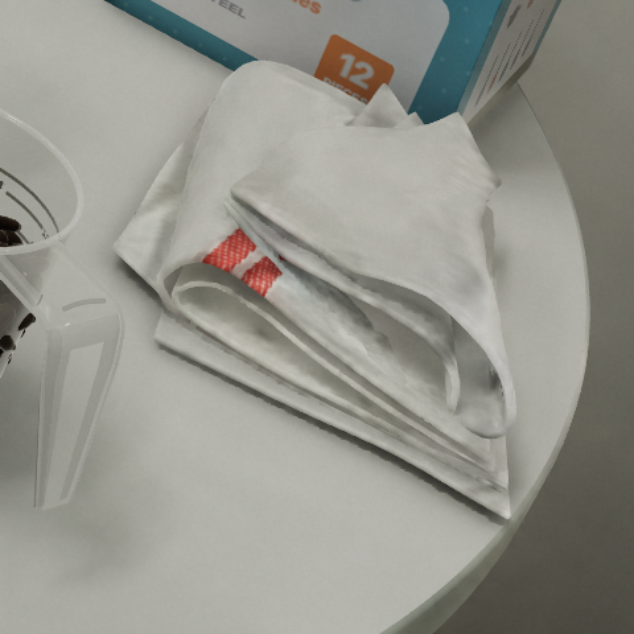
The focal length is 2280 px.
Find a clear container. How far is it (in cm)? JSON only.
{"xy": [27, 181], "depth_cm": 68.7}
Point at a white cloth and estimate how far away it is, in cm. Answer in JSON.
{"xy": [374, 201], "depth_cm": 79.2}
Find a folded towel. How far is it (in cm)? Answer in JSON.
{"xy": [272, 321], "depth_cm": 76.4}
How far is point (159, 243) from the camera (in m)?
0.81
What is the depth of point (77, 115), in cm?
87.3
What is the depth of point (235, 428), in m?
0.75
